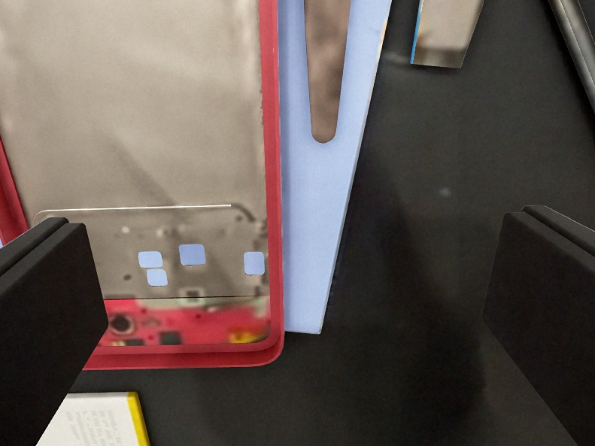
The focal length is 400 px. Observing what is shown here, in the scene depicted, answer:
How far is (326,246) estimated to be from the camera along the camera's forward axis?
4.44 inches

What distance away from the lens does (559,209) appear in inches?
4.72

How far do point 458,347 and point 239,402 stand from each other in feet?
0.256

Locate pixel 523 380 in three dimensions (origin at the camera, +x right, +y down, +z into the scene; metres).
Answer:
(0.078, 0.055, 0.145)

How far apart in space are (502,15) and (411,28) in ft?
0.068

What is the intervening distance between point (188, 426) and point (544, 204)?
0.140m

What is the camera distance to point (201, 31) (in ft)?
0.293

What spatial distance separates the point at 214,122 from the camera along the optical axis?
0.097m

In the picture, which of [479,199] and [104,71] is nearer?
[104,71]

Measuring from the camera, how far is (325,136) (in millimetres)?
98

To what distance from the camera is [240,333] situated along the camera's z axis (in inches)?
4.78

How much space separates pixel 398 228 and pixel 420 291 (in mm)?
24

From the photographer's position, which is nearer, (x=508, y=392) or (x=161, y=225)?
(x=161, y=225)

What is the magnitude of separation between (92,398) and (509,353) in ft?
0.429

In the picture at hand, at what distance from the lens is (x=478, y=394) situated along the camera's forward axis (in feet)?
0.483

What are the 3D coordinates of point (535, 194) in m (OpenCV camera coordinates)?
(0.065, -0.008, 0.118)

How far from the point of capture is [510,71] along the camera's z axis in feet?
0.342

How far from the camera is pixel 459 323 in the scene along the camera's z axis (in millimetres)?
134

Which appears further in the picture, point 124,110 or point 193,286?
point 193,286

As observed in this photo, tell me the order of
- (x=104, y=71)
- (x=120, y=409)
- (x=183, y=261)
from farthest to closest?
(x=120, y=409), (x=183, y=261), (x=104, y=71)

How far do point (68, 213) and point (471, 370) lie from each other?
0.137 m

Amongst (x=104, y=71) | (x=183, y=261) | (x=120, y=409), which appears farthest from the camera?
(x=120, y=409)

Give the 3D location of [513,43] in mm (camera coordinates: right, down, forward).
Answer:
(51, -42, 102)
